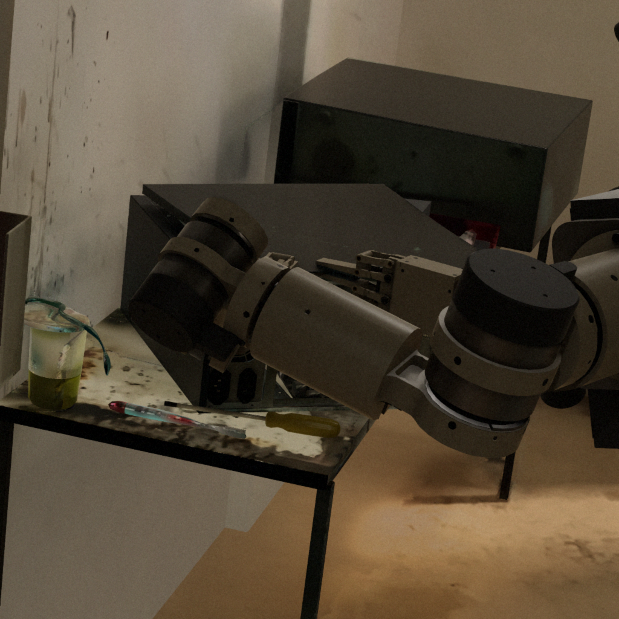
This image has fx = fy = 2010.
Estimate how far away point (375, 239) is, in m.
2.681
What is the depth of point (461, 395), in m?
1.818
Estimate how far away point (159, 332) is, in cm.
194.1
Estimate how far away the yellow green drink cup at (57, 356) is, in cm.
249.4
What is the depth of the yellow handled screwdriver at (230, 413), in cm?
254.1
